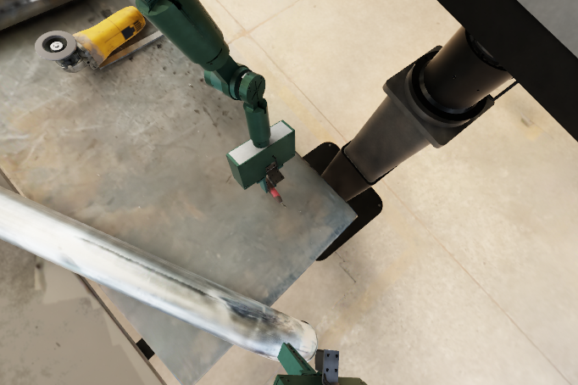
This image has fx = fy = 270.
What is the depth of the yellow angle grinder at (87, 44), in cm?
71.1
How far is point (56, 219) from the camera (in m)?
0.61
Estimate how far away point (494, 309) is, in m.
1.67
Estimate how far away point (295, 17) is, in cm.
207.3
